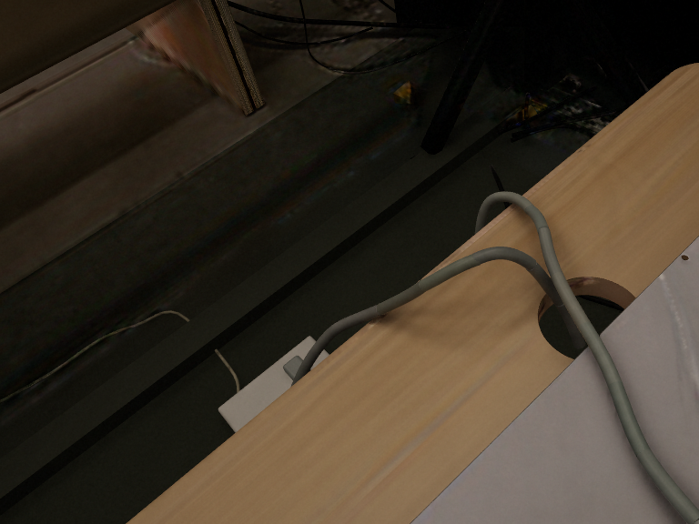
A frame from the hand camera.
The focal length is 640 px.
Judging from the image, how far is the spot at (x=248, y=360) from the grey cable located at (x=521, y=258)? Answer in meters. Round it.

0.90 meters

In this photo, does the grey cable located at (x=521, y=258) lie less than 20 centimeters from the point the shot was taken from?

No

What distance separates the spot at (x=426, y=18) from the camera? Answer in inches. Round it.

62 inches

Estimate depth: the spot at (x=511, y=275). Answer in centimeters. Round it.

39 centimeters

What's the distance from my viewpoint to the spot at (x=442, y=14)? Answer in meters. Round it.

1.57 meters

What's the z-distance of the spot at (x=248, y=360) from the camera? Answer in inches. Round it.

46 inches

